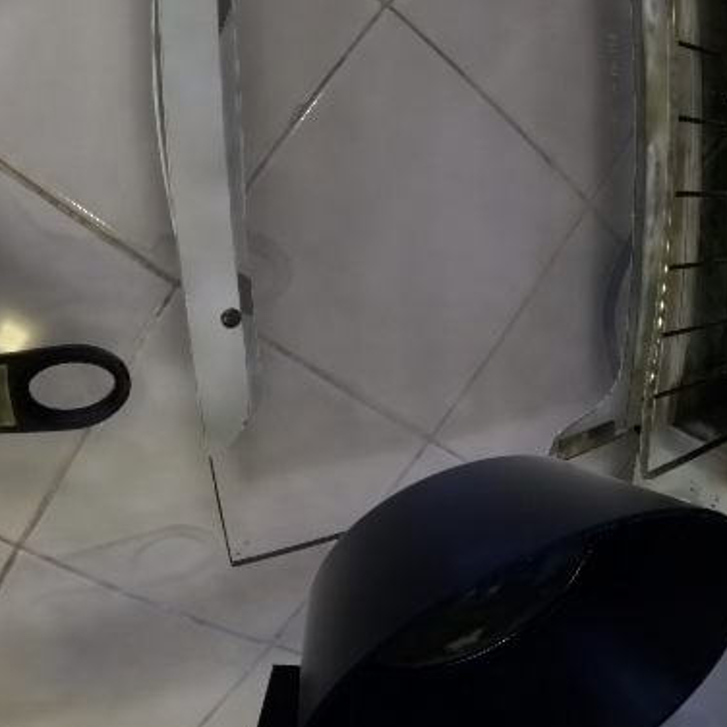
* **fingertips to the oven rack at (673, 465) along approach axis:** 7 cm.
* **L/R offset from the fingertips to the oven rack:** 11 cm to the right.
